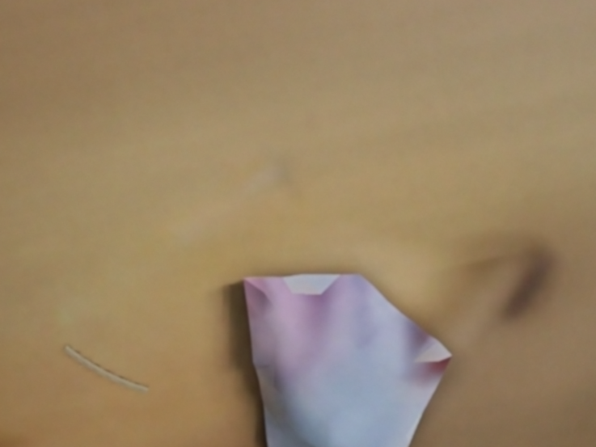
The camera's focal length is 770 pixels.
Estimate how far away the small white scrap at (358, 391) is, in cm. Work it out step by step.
Real span ≈ 2.8 cm
Endpoints: (263, 402), (438, 382)
Apparent span = √((438 - 263)² + (402 - 382)²) = 176 px
Distance from the camera = focal length × real span / apparent span = 770 × 2.8 / 176 = 12.2 cm
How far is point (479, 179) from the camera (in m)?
0.121
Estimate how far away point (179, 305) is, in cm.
12.3
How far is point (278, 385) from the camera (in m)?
0.116
